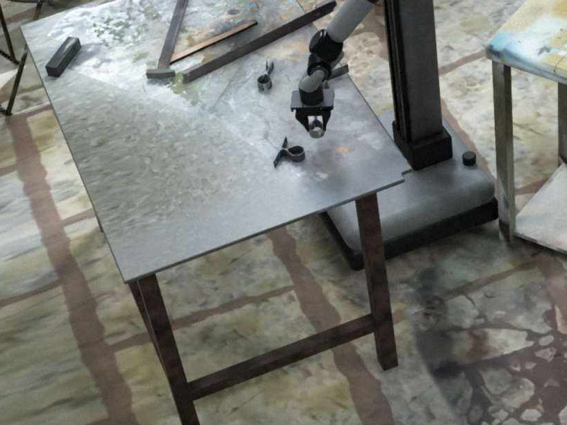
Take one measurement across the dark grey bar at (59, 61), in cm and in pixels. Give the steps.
Real size ≈ 14.3 cm
Opposite edges: (48, 76), (78, 37)
Apparent size = sqrt((78 - 48)^2 + (76 - 37)^2) = 49 px
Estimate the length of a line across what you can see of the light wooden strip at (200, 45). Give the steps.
Real size ≈ 26.4 cm
Opposite edges: (170, 59), (256, 20)
Apparent size = sqrt((256 - 170)^2 + (59 - 20)^2) = 94 px
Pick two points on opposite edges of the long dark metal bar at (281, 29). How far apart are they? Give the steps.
Real size ≈ 48.2 cm
Opposite edges: (183, 78), (336, 2)
Apparent size = sqrt((336 - 183)^2 + (78 - 2)^2) = 171 px
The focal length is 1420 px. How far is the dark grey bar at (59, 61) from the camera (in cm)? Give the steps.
Distance from the camera = focal length * real size / apparent size = 1420 * 14.3 / 49 = 414.4 cm
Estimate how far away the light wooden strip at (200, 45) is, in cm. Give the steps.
Distance from the camera = focal length * real size / apparent size = 1420 * 26.4 / 94 = 398.8 cm
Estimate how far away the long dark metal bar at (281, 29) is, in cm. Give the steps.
Distance from the camera = focal length * real size / apparent size = 1420 * 48.2 / 171 = 400.3 cm
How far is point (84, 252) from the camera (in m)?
4.50
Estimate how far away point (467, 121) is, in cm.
465.3
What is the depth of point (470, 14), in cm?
504.7
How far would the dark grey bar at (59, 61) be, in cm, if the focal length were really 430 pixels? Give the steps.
Distance from the camera = focal length * real size / apparent size = 430 * 14.3 / 49 = 125.5 cm
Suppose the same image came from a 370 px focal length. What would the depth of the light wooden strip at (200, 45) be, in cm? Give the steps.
Distance from the camera = focal length * real size / apparent size = 370 * 26.4 / 94 = 103.9 cm
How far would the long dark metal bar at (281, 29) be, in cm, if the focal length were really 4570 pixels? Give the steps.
Distance from the camera = focal length * real size / apparent size = 4570 * 48.2 / 171 = 1288.2 cm
